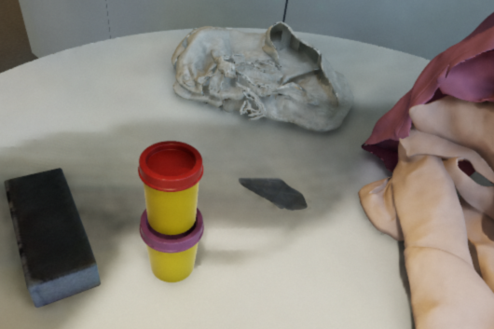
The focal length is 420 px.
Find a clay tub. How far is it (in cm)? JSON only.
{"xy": [175, 178], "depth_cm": 26.5}
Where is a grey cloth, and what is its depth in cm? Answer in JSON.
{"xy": [240, 83], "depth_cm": 50.9}
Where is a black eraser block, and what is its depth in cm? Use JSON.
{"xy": [48, 277], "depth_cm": 30.6}
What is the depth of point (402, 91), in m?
0.611
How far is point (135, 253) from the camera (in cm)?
36.1
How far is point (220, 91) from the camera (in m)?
0.514
